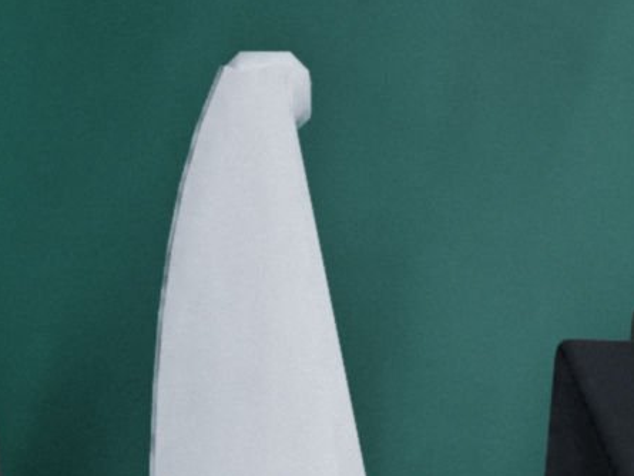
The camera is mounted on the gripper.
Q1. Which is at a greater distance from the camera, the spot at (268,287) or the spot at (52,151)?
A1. The spot at (52,151)

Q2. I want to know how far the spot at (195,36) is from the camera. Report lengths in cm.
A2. 12.3cm

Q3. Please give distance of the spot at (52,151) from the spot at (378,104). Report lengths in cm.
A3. 2.3cm

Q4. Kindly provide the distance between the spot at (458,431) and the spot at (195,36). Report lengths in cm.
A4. 3.4cm

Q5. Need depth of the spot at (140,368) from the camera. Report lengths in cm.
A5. 12.4cm

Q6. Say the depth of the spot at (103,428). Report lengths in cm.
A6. 12.4cm

